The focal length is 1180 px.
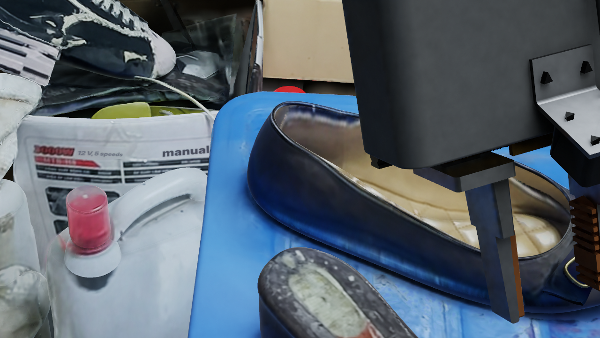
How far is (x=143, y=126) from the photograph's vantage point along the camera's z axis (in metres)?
1.139

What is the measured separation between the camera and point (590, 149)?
1.390ft

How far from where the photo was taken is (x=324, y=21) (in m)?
1.282

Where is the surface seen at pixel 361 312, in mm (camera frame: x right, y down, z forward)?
(32, 75, 620)

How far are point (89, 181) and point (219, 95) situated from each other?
0.186 m

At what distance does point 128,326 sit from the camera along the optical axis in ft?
3.855

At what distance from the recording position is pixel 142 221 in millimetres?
1101

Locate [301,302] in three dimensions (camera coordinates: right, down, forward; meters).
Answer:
(0.001, 0.070, 0.620)

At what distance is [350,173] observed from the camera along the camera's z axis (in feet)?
2.519

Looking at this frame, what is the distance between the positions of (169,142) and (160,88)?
0.417 ft

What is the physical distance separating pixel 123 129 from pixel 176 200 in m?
0.087

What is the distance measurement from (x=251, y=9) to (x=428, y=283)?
0.836 m

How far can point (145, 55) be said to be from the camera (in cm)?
121.8

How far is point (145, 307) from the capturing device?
116.2 centimetres

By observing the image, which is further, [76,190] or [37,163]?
[37,163]

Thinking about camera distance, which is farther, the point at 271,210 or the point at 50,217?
the point at 50,217

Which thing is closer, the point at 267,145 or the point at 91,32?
the point at 267,145

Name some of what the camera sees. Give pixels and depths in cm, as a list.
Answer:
- thin white strip (200, 106): 114.1 cm
